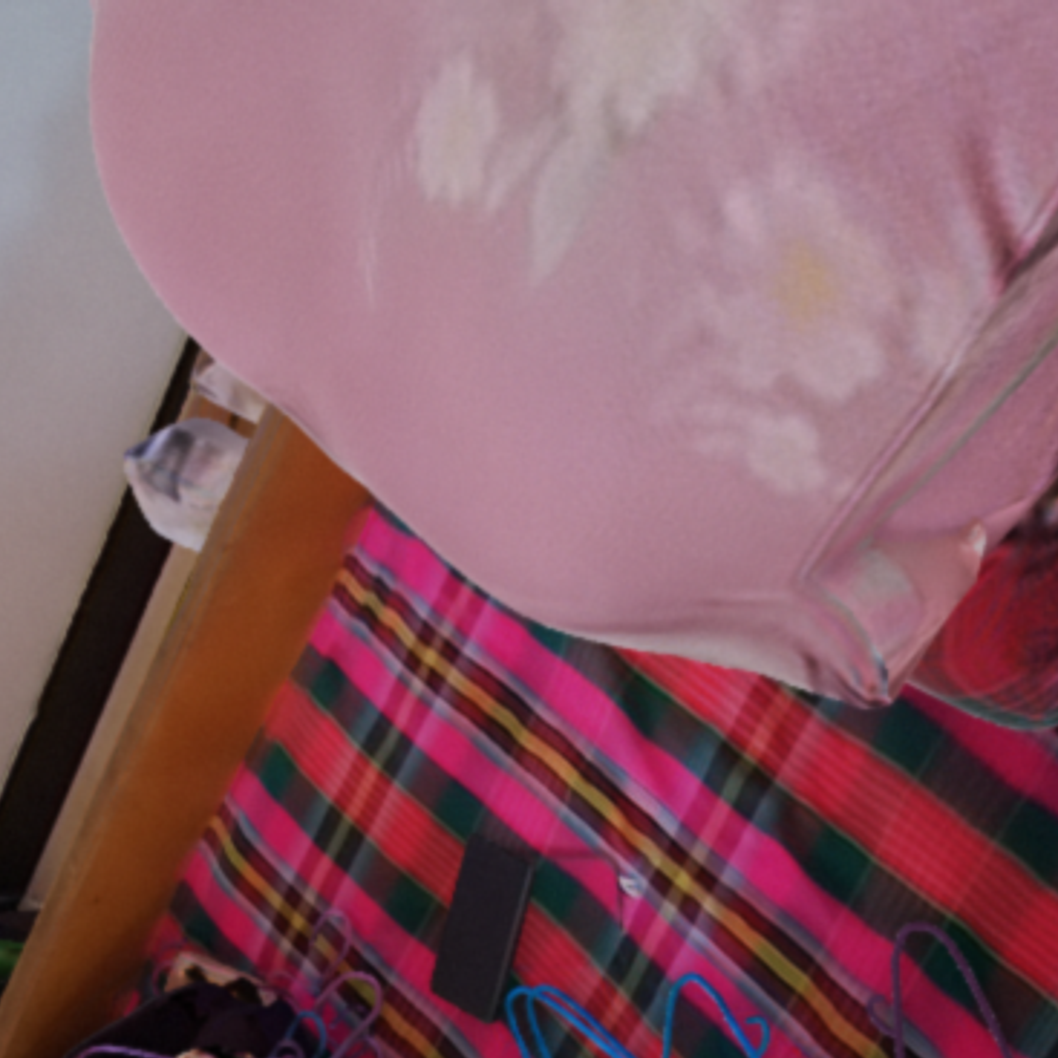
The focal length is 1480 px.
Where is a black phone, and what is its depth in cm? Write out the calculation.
Pixel: (465, 978)
Opposite edges: (461, 1011), (504, 848)
Size in pixels = √((504 - 461)² + (1011 - 848)²) = 169 px
Real size ≈ 14.5 cm
Depth = focal length × real size / size in pixels = 1480 × 14.5 / 169 = 127.0 cm
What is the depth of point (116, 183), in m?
0.865
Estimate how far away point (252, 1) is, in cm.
77.5
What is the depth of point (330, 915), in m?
1.339
